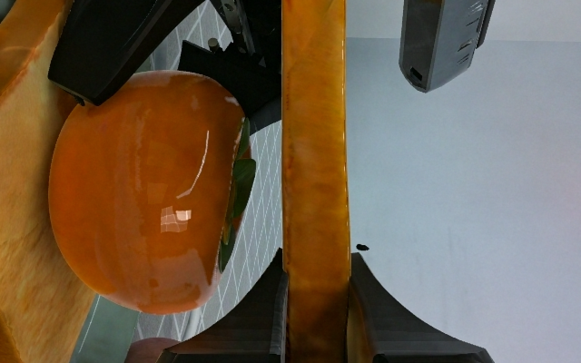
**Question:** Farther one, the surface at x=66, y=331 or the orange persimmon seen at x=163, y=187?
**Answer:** The surface at x=66, y=331

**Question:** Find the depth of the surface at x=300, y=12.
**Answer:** Around 18.3 centimetres

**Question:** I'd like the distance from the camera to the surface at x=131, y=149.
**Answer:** Around 19.2 centimetres

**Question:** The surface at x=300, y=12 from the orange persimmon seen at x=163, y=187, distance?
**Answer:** Around 6.0 centimetres

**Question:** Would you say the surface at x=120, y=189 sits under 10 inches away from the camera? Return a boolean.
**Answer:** True

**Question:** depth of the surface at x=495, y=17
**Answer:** Around 145.2 centimetres

